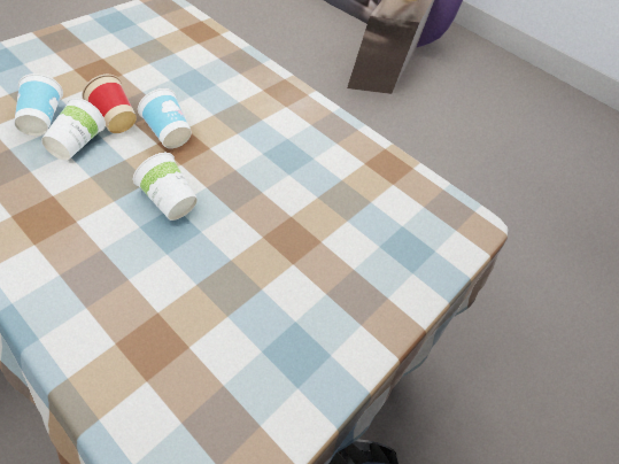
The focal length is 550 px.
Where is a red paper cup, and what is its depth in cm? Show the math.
Pixel: (111, 94)
Edges: (95, 77), (122, 131)
Span in pixels = √((122 - 95)² + (131 - 77)²) = 60 px
Actual span ≈ 10.0 cm
Distance from the camera = focal length · actual span / span in pixels = 550 · 10.0 / 60 = 91.7 cm
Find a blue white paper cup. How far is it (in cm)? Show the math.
Pixel: (154, 114)
Edges: (148, 93), (186, 141)
Span in pixels = √((186 - 148)² + (141 - 93)²) = 61 px
Actual span ≈ 10.1 cm
Distance from the camera = focal length · actual span / span in pixels = 550 · 10.1 / 61 = 91.1 cm
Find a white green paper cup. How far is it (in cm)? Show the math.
Pixel: (161, 186)
Edges: (145, 160), (191, 208)
Span in pixels = √((191 - 145)² + (208 - 160)²) = 66 px
Actual span ≈ 10.0 cm
Distance from the camera = focal length · actual span / span in pixels = 550 · 10.0 / 66 = 83.3 cm
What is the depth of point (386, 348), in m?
0.730
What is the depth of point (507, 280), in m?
1.404
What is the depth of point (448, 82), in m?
2.005
